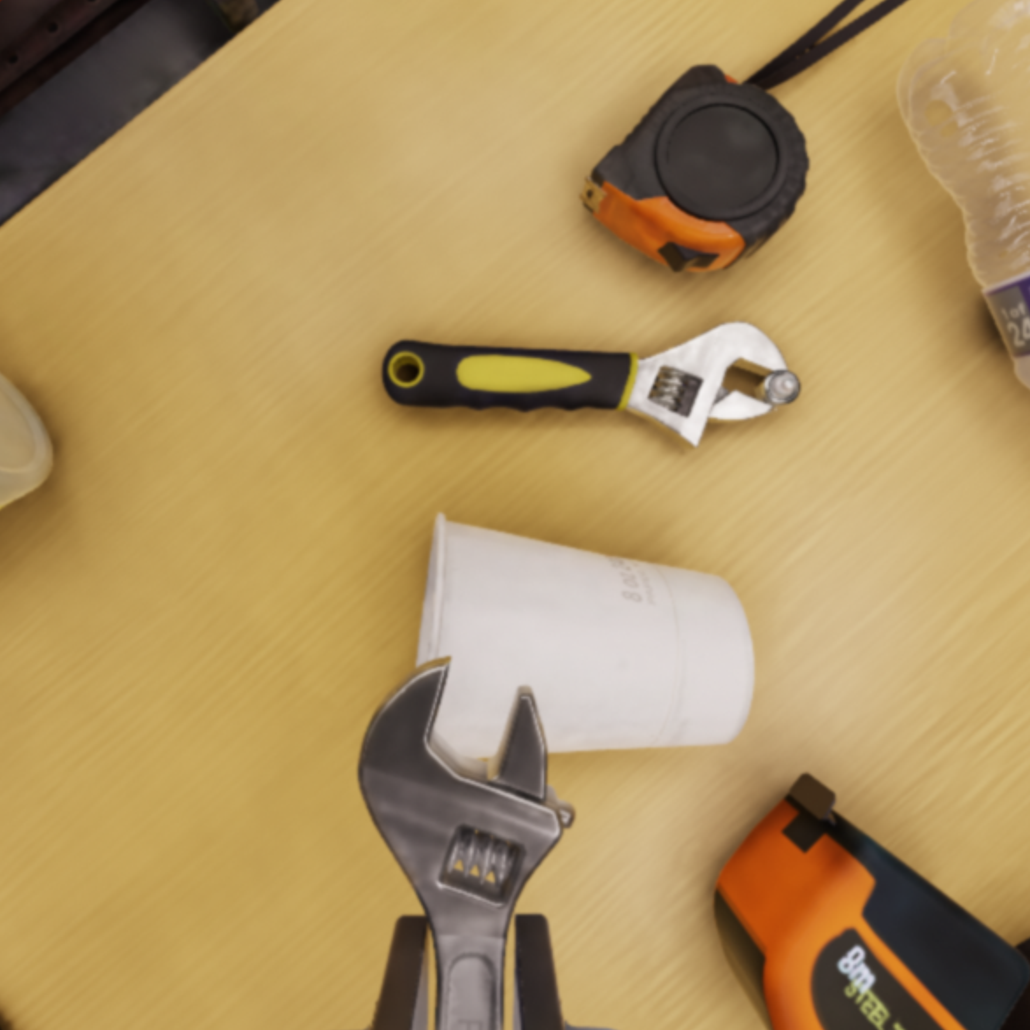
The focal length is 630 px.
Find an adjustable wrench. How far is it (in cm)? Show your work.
Pixel: (490, 386)
Endpoints: (396, 403), (798, 380)
Apparent size = √((798 - 396)² + (403 - 380)²) = 403 px
Physical size ≈ 16.0 cm
Distance from the camera = focal length × physical size / apparent size = 630 × 16.0 / 403 = 25.0 cm
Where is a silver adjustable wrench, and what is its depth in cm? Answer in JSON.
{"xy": [422, 776], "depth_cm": 12.4}
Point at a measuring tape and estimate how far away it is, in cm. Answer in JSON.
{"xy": [748, 174], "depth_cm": 24.4}
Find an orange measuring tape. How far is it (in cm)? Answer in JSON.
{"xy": [813, 969], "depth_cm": 21.0}
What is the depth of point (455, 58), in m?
0.289
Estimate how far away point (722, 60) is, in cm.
28.7
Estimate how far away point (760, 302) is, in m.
0.279
